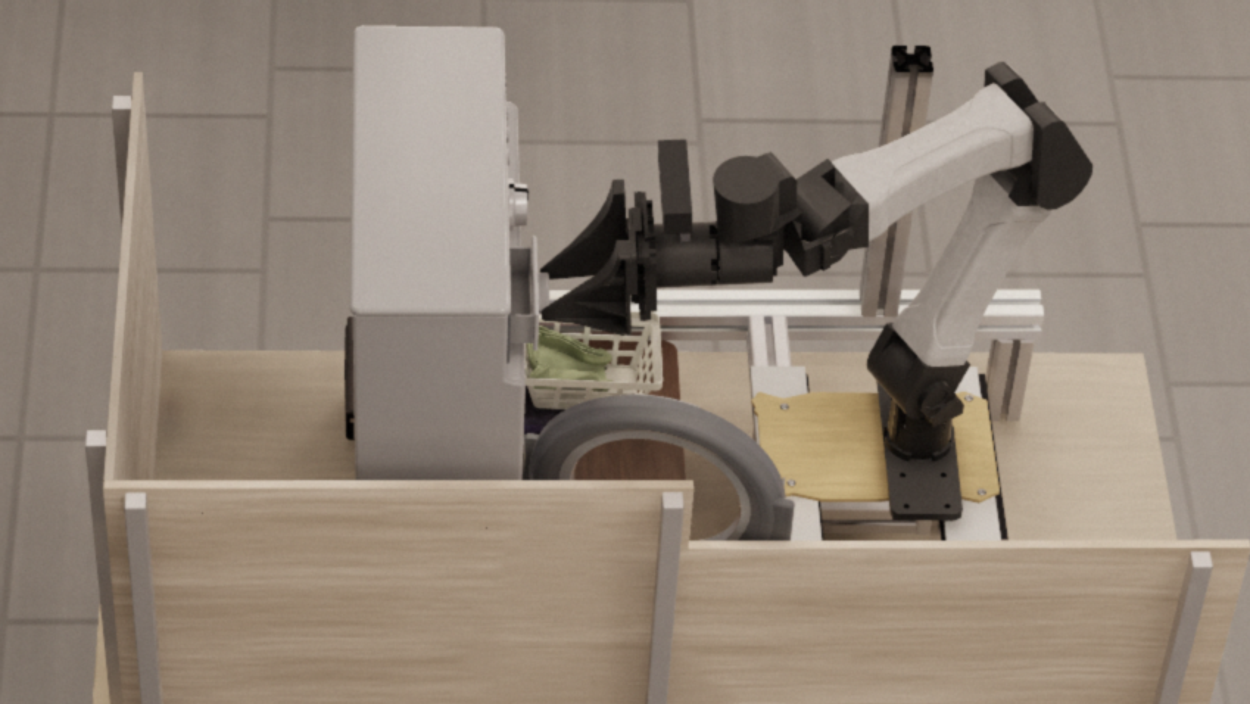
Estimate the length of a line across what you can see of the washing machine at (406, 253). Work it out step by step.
True size ≈ 13.8 cm
Opposite edges: (350, 253), (509, 253)
Size in the image = 509 − 350 = 159 px
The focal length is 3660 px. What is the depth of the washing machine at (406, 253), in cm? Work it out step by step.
Depth = focal length × true size / size in the image = 3660 × 13.8 / 159 = 317.7 cm
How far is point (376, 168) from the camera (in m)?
3.270
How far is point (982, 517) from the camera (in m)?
3.559
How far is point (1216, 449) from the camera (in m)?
4.888
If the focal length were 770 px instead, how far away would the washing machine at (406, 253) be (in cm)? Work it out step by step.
Depth = focal length × true size / size in the image = 770 × 13.8 / 159 = 66.8 cm
